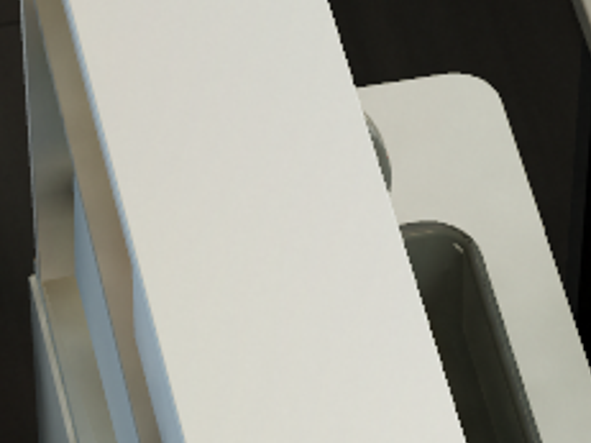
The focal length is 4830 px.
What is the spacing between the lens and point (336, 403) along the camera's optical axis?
2252mm

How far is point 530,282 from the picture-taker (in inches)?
111.25

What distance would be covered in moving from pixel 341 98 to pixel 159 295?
15.4 centimetres

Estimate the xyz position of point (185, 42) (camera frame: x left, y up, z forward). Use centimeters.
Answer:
(5.5, 8.9, 240.3)

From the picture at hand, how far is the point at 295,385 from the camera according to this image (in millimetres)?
2259

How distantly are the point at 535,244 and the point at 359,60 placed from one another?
872 mm

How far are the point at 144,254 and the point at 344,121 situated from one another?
129mm

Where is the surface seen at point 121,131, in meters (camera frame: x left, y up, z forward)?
(0.085, 0.044, 2.363)

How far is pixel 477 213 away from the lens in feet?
9.386

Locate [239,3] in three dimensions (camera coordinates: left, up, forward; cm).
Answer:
(2.8, 10.9, 242.0)

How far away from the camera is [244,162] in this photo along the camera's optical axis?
2.350m

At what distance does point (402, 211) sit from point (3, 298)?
2.422ft

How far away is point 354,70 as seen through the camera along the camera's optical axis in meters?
3.694

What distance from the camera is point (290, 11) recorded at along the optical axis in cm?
241.7

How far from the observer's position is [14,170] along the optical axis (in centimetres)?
362.6

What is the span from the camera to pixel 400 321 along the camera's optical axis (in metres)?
2.284
